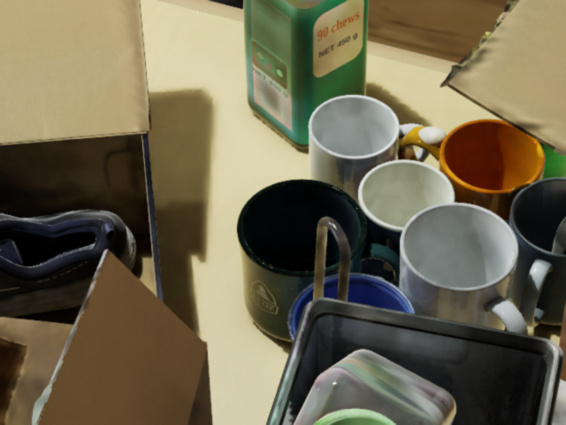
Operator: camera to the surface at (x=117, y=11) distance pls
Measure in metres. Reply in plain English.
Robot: The surface at (x=117, y=11) sits about 1.4 meters away.
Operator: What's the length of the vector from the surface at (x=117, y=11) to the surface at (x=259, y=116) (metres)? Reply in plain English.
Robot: It's about 0.2 meters.
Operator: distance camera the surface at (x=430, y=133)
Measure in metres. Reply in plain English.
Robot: The depth is 1.4 meters.
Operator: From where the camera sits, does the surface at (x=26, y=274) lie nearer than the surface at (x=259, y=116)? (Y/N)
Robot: Y
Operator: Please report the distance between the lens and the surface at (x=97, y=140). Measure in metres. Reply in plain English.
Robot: The depth is 1.4 meters.
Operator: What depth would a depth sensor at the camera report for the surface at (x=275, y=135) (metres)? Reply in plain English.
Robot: 1.6 meters or so.
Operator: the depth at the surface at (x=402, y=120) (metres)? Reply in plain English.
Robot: Around 1.6 meters.
